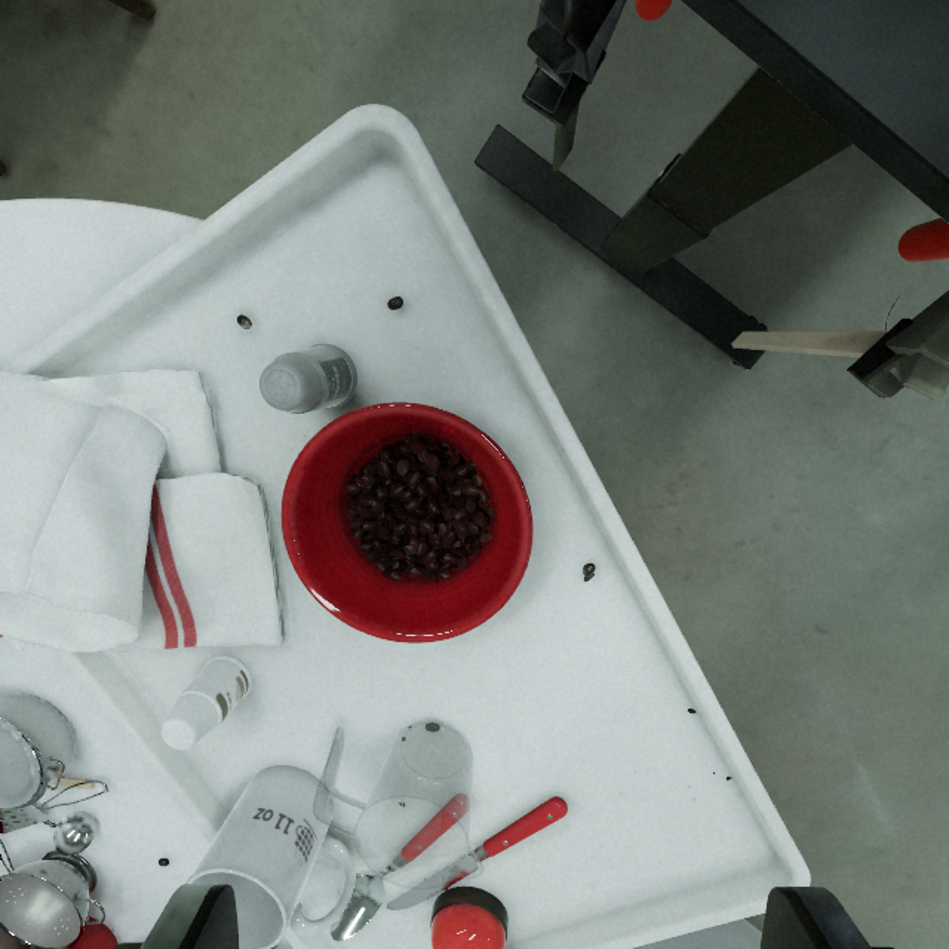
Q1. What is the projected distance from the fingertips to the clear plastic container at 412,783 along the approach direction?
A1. 253mm.

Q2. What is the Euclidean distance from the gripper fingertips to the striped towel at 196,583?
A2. 391mm.

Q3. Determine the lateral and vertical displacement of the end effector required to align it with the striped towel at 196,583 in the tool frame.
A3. Left by 215mm; down by 82mm.

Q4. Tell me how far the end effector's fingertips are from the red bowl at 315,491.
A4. 301mm.

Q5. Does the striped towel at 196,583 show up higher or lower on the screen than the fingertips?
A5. Higher.

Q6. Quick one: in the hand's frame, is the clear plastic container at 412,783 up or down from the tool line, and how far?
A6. Down by 202mm.

